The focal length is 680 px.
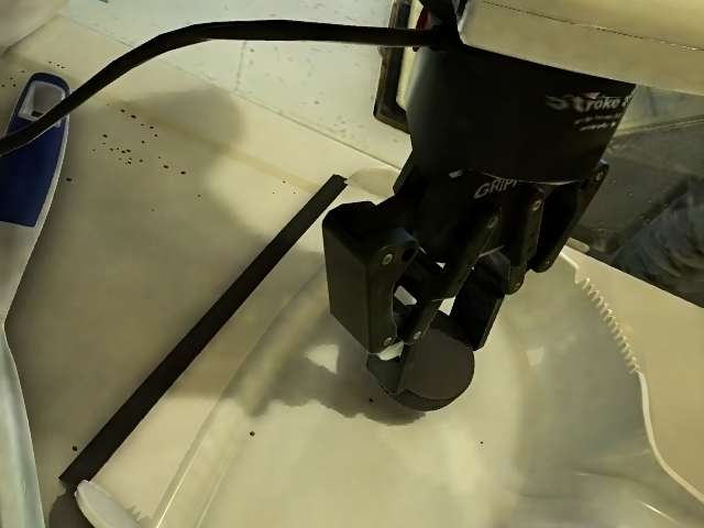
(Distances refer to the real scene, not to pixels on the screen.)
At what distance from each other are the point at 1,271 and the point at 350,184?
196 mm

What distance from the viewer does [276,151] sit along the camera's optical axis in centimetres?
40.0

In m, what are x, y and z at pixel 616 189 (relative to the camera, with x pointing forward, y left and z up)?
(0.566, -0.221, 0.062)

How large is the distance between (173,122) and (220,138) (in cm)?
2.7

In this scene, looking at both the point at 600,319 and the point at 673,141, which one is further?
the point at 673,141

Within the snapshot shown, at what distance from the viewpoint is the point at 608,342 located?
355 millimetres

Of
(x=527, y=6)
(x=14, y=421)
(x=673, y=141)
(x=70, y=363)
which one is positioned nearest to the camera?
(x=527, y=6)

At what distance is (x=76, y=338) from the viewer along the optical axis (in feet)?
0.954

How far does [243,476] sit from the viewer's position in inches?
11.21

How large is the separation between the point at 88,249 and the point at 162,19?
0.994 ft

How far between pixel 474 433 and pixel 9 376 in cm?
21.7

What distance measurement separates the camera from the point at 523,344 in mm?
387

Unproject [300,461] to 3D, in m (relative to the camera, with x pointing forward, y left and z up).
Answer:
(0.299, 0.023, -0.087)

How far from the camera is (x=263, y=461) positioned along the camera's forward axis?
0.957 ft

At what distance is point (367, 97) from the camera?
0.606 m

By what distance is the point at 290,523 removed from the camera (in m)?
0.282

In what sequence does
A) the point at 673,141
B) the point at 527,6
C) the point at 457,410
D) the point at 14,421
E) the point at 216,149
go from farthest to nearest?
the point at 673,141
the point at 216,149
the point at 457,410
the point at 14,421
the point at 527,6

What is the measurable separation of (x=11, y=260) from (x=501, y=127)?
0.200 metres

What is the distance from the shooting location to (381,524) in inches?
11.74

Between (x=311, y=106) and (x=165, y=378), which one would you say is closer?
(x=165, y=378)

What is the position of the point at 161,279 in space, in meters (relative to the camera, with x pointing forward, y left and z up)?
(0.323, 0.091, -0.008)

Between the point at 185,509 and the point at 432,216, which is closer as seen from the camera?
the point at 432,216
